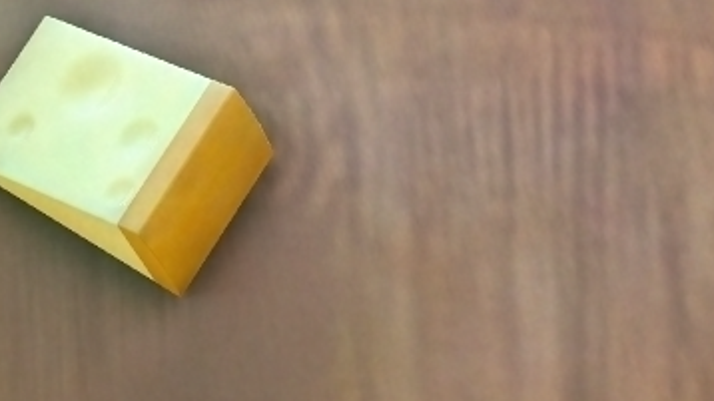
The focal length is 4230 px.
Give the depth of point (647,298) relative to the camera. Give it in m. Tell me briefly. Close to 0.888 m.
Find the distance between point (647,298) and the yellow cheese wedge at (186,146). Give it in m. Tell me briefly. Somewhere around 0.104 m.
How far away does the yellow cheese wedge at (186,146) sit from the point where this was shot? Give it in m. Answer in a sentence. Its depth is about 0.861 m.
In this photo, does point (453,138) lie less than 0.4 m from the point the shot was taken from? No
